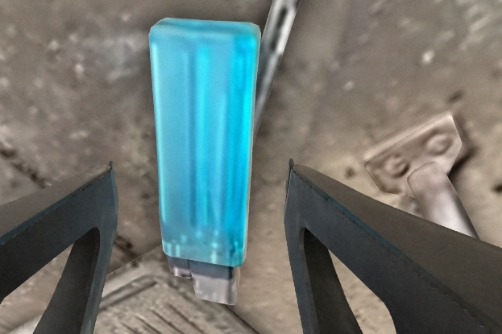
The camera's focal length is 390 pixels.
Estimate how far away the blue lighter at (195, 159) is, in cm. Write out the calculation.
Real span ≈ 2.3 cm
Edge pixels: (157, 157), (251, 164)
Apparent span = √((251 - 157)² + (164 - 157)²) = 94 px
Depth = focal length · real span / apparent span = 390 · 2.3 / 94 = 9.5 cm
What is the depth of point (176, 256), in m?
0.11
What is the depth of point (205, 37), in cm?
8.0
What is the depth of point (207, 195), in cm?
9.8
